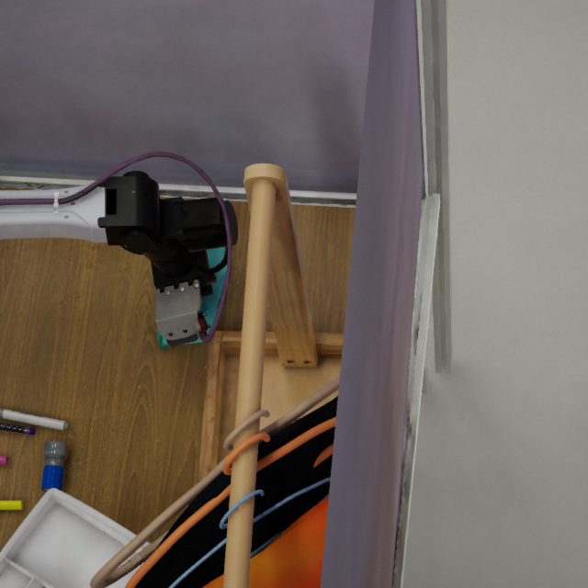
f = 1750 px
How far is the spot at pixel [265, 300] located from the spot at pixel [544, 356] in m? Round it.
1.4 m
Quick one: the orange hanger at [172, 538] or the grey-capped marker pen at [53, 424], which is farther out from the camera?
the grey-capped marker pen
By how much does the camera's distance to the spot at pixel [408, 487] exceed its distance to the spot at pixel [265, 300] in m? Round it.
0.5 m
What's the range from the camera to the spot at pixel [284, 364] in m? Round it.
2.4 m
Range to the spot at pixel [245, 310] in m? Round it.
1.8 m
